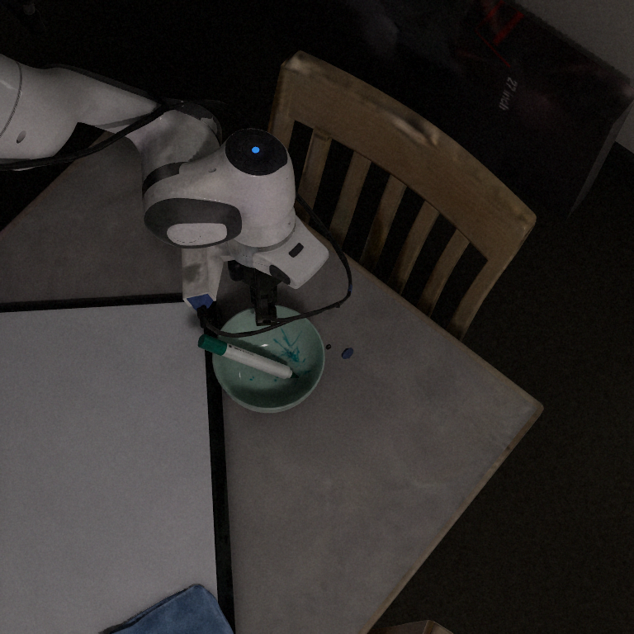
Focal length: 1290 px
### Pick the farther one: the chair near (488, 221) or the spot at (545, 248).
The spot at (545, 248).

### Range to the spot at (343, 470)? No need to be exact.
174 centimetres.

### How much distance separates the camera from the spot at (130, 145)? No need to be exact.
192 centimetres.

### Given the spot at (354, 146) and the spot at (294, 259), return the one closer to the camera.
The spot at (294, 259).

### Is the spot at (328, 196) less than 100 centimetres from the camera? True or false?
False.

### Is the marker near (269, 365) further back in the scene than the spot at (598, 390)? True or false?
False.

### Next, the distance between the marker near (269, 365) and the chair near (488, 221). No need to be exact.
36 centimetres.

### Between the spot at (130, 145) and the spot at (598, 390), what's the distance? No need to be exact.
116 centimetres.

